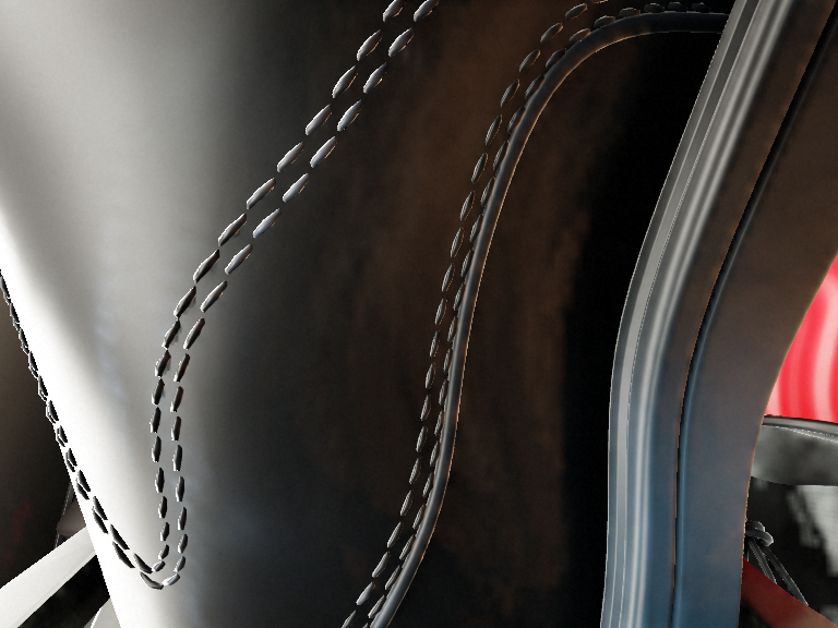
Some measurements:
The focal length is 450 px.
Q1. What horizontal-and-vertical displacement aligns the gripper with point (825, 528), in cm? Number only. Use signs: + is left and down.
A1. (-16.1, 7.6)

Q2. distance camera point (809, 450)
Give it in cm. Number only.
A2. 16.8

Q3. How far off is point (812, 402) from whoever took this picture, in cm? Number only.
A3. 21.4

Q4. Could you tell me how far to the left or right point (812, 402) is from the fingers, in cm? Number only. Use signs: + is left.
A4. -19.1

Q5. By how much should the gripper move forward to bring its tips level with point (825, 528), in cm? Number only.
A5. 3.9

Q6. Which way is point (809, 450) from the gripper, left or right?
A6. right

